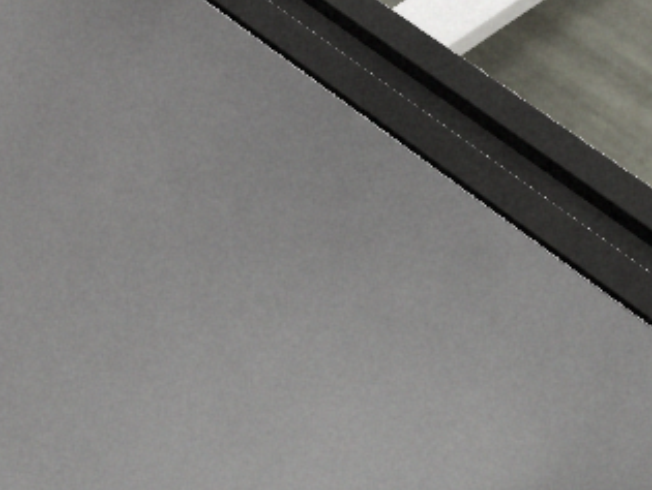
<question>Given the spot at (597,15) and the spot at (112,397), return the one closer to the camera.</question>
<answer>spot at (112,397)</answer>
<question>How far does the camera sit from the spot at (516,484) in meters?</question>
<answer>0.419</answer>
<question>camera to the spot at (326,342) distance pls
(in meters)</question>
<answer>0.447</answer>
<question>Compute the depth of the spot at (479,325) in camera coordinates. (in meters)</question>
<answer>0.448</answer>
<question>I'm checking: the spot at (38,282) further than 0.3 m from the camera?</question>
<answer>Yes</answer>
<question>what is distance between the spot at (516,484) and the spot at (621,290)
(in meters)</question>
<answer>0.062</answer>
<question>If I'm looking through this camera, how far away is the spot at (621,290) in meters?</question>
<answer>0.460</answer>
